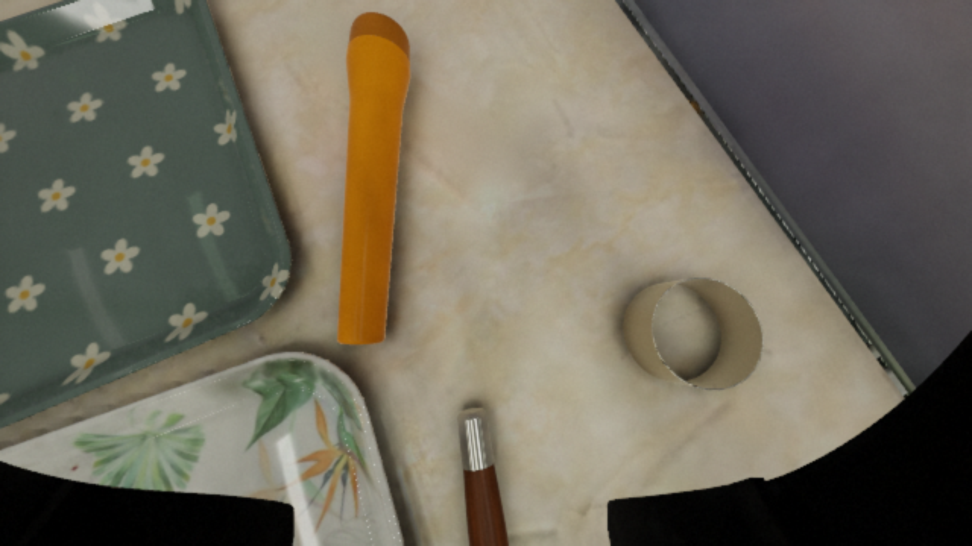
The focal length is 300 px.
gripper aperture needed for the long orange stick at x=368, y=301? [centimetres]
3.4cm
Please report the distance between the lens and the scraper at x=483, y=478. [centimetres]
18.5cm
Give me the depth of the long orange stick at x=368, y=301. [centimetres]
19.3cm
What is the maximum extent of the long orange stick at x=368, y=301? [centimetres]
22.6cm
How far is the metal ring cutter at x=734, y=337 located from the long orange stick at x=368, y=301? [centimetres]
24.3cm
